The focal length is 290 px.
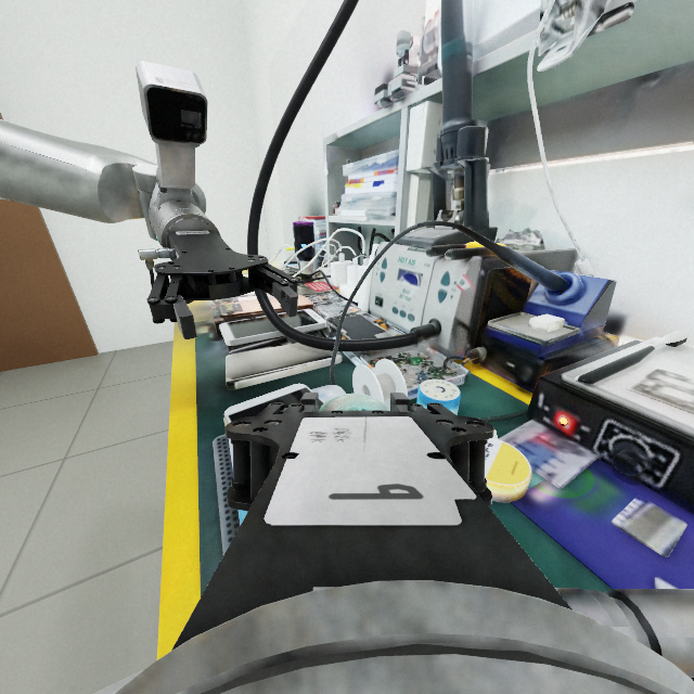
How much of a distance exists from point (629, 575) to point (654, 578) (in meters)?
0.011

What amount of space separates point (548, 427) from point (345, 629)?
31.4 centimetres

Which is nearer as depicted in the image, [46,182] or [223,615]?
[223,615]

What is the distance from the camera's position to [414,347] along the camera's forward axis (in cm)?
41.4

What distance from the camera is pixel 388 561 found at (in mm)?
40

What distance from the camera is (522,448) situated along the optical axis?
24.2 centimetres

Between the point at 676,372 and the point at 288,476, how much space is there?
0.358 meters

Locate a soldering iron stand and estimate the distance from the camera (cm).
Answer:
(590, 301), 32.7 cm

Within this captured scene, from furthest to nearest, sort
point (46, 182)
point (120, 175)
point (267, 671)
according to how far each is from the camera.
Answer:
1. point (120, 175)
2. point (46, 182)
3. point (267, 671)

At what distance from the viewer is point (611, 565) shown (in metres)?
0.164

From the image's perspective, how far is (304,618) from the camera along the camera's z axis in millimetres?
17

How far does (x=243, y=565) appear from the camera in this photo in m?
0.040

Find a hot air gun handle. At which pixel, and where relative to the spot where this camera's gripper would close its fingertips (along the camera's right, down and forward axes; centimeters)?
[462,20], offset (12.3, -39.6, 15.6)

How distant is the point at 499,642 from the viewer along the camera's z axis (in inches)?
0.60

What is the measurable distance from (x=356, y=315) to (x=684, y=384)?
1.275 ft

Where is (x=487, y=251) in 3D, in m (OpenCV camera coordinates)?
(0.164, -0.112, 0.341)

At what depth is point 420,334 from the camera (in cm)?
36.8

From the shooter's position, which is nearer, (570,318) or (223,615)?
(223,615)

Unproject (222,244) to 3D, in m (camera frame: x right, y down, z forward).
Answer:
(-0.119, -0.098, 0.280)
